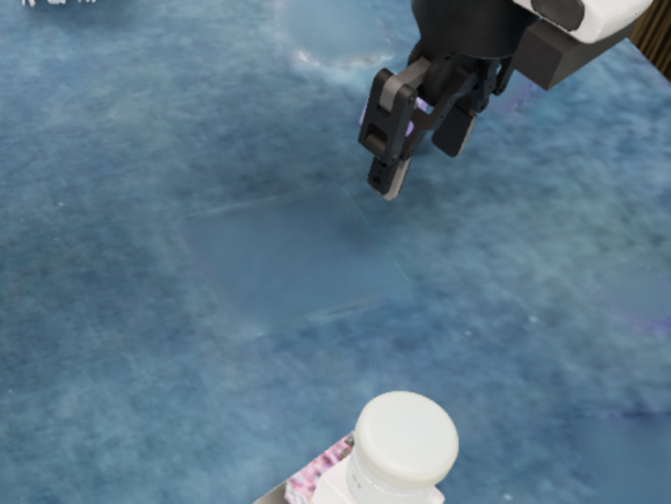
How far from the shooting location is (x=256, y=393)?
76.1cm

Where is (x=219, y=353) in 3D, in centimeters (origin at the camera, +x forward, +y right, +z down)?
(77.6, -7.6, 6.6)

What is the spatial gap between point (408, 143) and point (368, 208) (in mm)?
187

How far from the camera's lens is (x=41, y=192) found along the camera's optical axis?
83.6 centimetres

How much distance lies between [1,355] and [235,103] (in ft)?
1.010

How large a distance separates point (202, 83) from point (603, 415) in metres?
0.408

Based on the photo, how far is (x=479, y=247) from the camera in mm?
900

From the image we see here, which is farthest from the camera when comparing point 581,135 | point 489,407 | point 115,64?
point 581,135

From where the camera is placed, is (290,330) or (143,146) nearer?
(290,330)

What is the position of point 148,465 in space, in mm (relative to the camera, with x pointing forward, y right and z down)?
(707, -111, 127)

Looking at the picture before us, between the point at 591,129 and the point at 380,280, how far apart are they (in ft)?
0.960

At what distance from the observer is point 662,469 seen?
0.796 m

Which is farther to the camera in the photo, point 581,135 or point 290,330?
point 581,135

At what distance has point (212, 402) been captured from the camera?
749 millimetres

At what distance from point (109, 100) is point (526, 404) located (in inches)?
15.46

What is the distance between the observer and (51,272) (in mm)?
790

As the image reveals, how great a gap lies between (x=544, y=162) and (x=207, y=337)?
0.356 metres

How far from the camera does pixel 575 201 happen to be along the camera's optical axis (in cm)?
96.4

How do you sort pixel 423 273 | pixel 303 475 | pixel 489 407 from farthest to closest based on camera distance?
pixel 423 273
pixel 489 407
pixel 303 475

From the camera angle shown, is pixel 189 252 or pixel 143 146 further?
pixel 143 146

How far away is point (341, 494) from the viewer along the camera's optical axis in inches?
25.56

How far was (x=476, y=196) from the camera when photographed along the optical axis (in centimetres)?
93.9

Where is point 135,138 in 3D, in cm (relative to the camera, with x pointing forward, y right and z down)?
(89.5, -15.1, -8.6)
